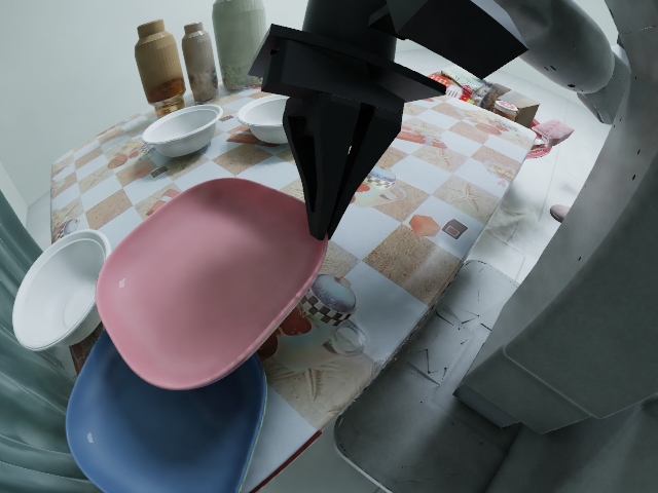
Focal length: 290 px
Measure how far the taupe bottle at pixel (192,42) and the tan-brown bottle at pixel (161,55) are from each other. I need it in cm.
8.0 centimeters
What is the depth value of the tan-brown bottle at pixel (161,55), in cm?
41.4 centimeters
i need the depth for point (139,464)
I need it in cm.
12.7 centimeters
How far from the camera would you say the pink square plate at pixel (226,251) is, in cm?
19.4 centimeters
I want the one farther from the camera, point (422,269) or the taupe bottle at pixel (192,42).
The taupe bottle at pixel (192,42)
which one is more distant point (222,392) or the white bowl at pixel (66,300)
The white bowl at pixel (66,300)
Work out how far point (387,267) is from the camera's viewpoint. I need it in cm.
25.0 centimeters
